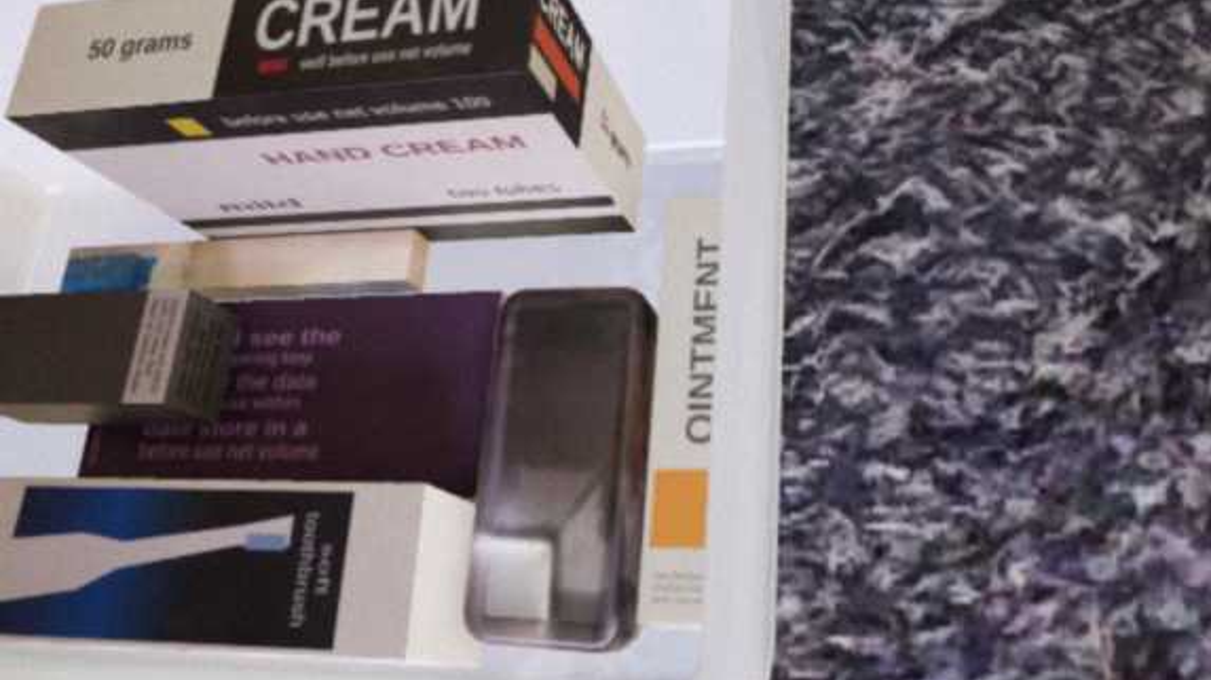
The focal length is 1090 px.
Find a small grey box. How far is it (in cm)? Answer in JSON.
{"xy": [189, 360], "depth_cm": 33.1}
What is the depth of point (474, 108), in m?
0.276
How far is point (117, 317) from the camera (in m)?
0.335
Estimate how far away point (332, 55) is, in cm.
27.3
